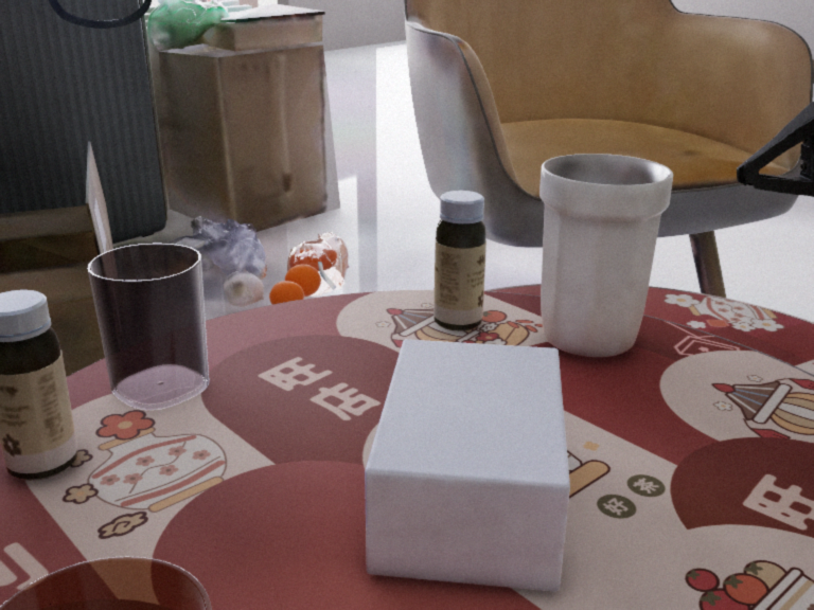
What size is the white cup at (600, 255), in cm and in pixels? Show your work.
Actual span ≈ 15.2 cm
Endpoints: (593, 356), (608, 154)
Apparent span = sqrt((608 - 593)^2 + (356 - 154)^2) = 203 px
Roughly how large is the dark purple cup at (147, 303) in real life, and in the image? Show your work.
Actual span ≈ 11.2 cm
Endpoints: (142, 243), (156, 409)
Apparent span = sqrt((156 - 142)^2 + (409 - 243)^2) = 167 px
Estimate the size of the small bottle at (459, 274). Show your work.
Actual span ≈ 10.8 cm
Endpoints: (458, 331), (461, 190)
Apparent span = sqrt((461 - 458)^2 + (331 - 190)^2) = 141 px
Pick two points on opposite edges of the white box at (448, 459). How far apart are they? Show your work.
Actual span ≈ 9.1 cm
Endpoints: (369, 452), (568, 471)
Apparent span = sqrt((568 - 369)^2 + (471 - 452)^2) = 200 px
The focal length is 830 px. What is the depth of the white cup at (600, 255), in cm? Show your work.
Distance = focal length * actual span / apparent span = 830 * 15.2 / 203 = 62.1 cm
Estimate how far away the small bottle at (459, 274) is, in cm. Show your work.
Distance = focal length * actual span / apparent span = 830 * 10.8 / 141 = 63.6 cm
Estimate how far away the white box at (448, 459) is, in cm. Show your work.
Distance = focal length * actual span / apparent span = 830 * 9.1 / 200 = 37.8 cm
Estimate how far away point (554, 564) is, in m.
0.382
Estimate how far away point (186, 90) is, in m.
1.979
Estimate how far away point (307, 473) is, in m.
0.475
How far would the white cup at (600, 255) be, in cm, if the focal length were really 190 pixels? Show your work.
Distance = focal length * actual span / apparent span = 190 * 15.2 / 203 = 14.2 cm
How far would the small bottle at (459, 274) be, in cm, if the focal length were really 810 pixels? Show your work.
Distance = focal length * actual span / apparent span = 810 * 10.8 / 141 = 62.0 cm
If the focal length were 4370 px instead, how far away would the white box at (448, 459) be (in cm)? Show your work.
Distance = focal length * actual span / apparent span = 4370 * 9.1 / 200 = 198.8 cm
